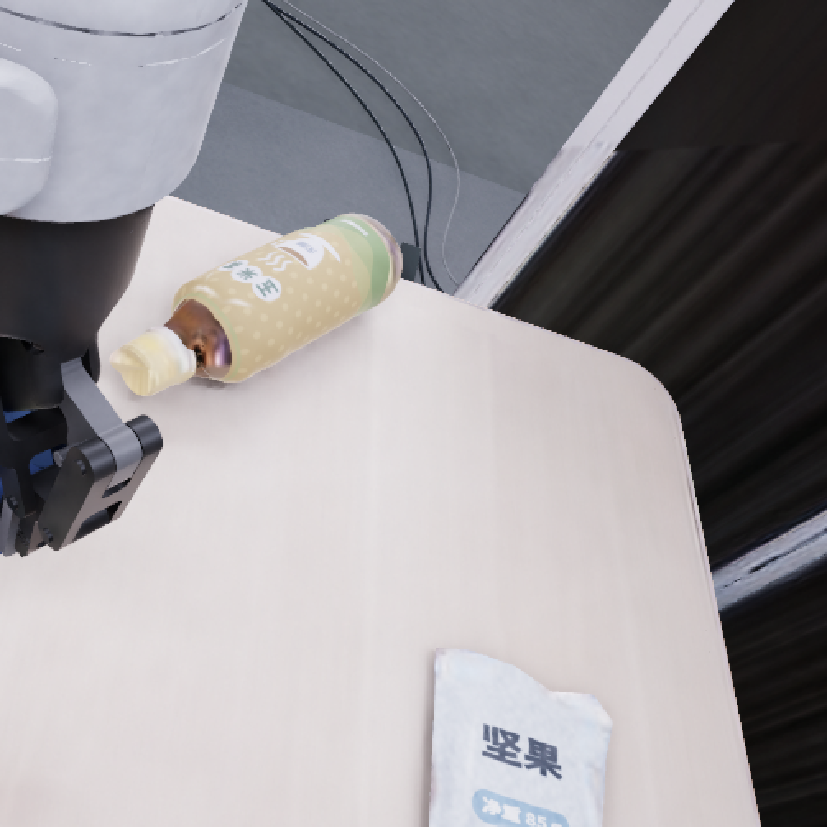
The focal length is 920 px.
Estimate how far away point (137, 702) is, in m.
0.447
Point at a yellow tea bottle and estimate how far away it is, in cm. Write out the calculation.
Pixel: (275, 285)
Opposite edges: (260, 246), (311, 341)
Apparent size = sqrt((311 - 260)^2 + (341 - 246)^2) = 108 px
True size ≈ 6.5 cm
Depth = focal length * true size / apparent size = 920 * 6.5 / 108 = 55.4 cm
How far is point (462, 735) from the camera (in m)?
0.491
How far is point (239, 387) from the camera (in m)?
0.566
